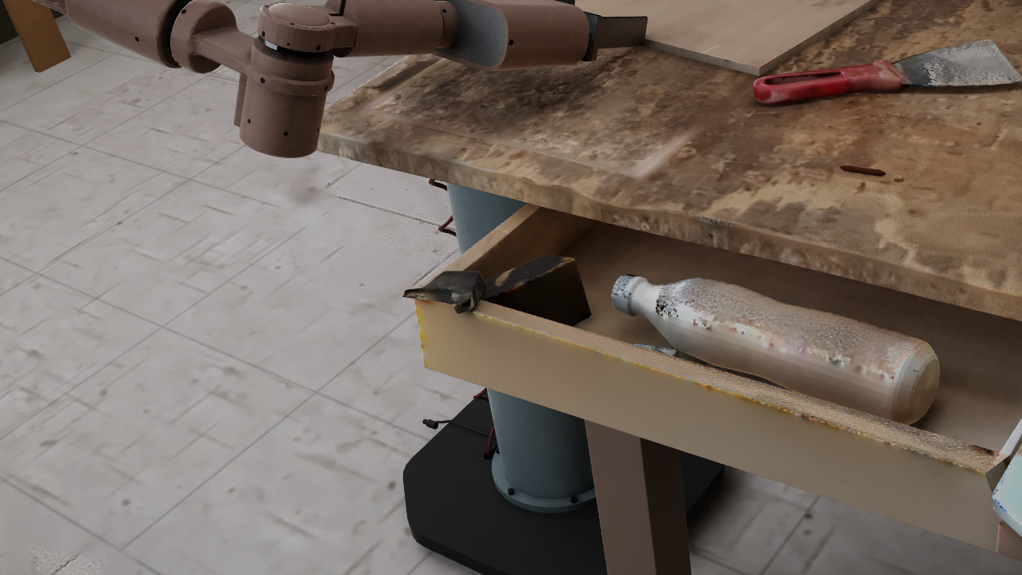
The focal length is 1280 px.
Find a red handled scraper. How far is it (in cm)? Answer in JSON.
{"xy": [959, 61], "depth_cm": 101.0}
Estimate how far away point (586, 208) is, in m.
0.94
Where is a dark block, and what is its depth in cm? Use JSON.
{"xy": [544, 290], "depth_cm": 93.5}
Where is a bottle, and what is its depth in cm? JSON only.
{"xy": [849, 349], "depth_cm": 80.3}
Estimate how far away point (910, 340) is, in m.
0.80
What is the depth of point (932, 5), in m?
1.12
